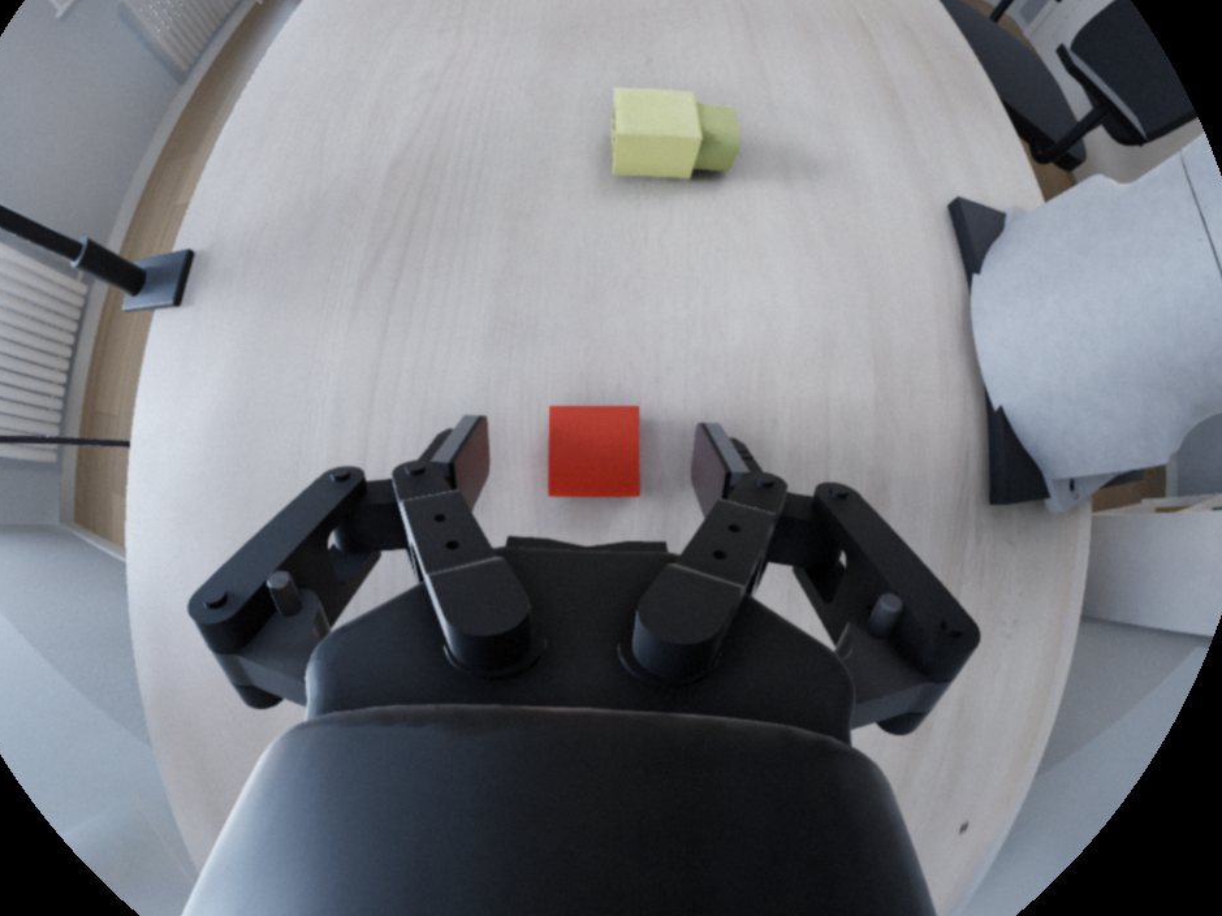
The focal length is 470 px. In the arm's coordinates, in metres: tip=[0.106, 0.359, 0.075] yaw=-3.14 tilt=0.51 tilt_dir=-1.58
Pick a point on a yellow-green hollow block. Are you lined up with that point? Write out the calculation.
Yellow-green hollow block: pixel (681, 139)
Spot straight below the gripper: (590, 451)
Error right in the picture ≈ 0.035 m
Error up in the picture ≈ 0.129 m
Picture right, in the arm's axes = (cos(yaw), sin(yaw)) = (cos(-3.14), sin(-3.14)) = (-1.000, -0.002)
Picture up, in the arm's axes = (-sin(yaw), cos(yaw)) = (0.002, -1.000)
Move = error right × picture right + error up × picture up = 0.035 × (-1.000, -0.002) + 0.129 × (0.002, -1.000) = (-0.035, -0.129) m
Target = tip + move = (0.106, 0.359) + (-0.035, -0.129) = (0.071, 0.230) m
Length of the move = √((-0.035)² + (-0.129)²) = 0.134 m
Lined up (within 0.02 m)? 0.134 ≥ 0.02, so no
